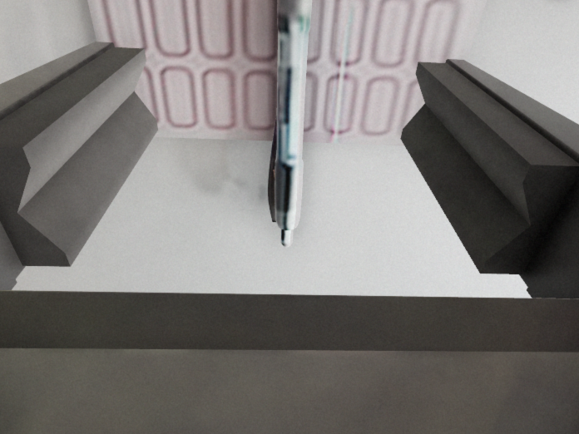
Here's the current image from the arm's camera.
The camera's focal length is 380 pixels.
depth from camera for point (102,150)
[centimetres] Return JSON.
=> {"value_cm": 8.0}
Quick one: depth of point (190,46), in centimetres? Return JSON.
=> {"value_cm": 12.8}
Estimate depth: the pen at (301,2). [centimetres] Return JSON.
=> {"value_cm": 11.1}
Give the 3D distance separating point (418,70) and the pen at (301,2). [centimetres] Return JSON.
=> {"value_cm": 4.0}
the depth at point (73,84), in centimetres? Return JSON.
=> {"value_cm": 7.2}
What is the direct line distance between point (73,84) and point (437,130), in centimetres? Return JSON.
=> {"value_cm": 7.9}
